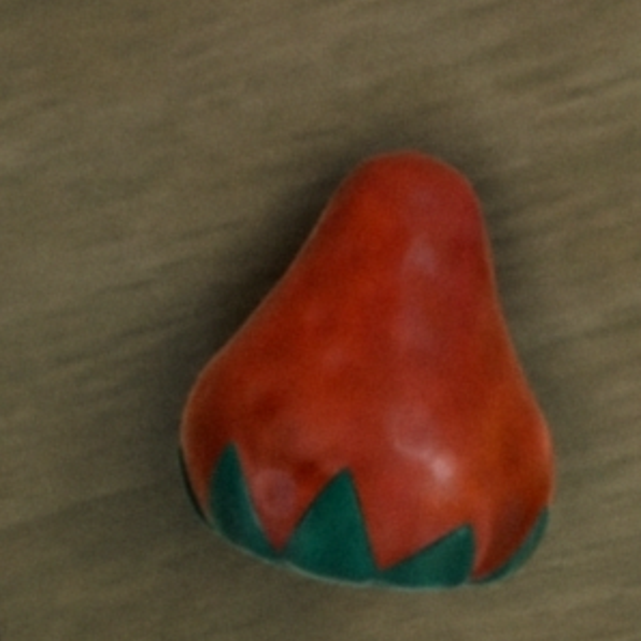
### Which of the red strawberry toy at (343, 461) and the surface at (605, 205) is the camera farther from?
The surface at (605, 205)

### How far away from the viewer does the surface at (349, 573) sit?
14.7 centimetres

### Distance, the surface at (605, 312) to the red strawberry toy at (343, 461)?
5.3 centimetres

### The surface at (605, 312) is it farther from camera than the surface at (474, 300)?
Yes

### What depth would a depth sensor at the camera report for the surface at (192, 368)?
18.7 centimetres

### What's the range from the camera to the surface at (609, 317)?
18.2 centimetres

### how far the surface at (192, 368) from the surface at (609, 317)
5.7 centimetres

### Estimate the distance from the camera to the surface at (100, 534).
20.2 centimetres

